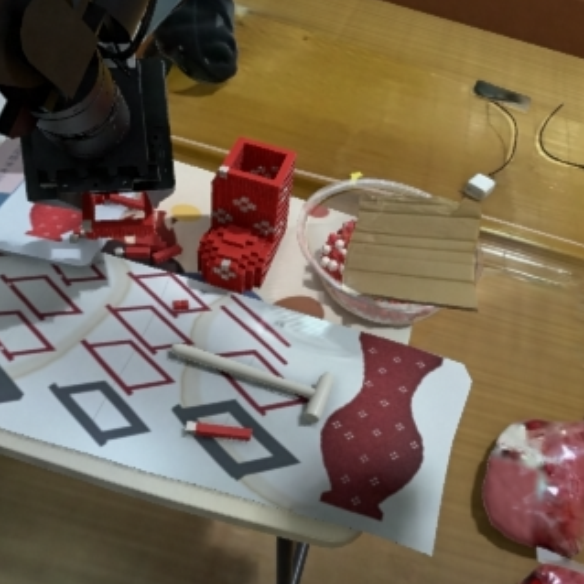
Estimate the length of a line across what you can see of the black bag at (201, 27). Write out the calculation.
Physical size ≈ 17.0 cm
Opposite edges: (180, 5), (237, 64)
Size in pixels = √((237 - 180)² + (64 - 5)²) = 82 px
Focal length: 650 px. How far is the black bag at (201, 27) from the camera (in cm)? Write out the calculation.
Depth = focal length · physical size / size in pixels = 650 · 17.0 / 82 = 134.8 cm
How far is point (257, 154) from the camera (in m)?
0.609
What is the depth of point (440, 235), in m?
0.635
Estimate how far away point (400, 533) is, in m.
0.488
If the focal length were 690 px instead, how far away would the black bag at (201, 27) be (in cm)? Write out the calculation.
Depth = focal length · physical size / size in pixels = 690 · 17.0 / 82 = 143.0 cm
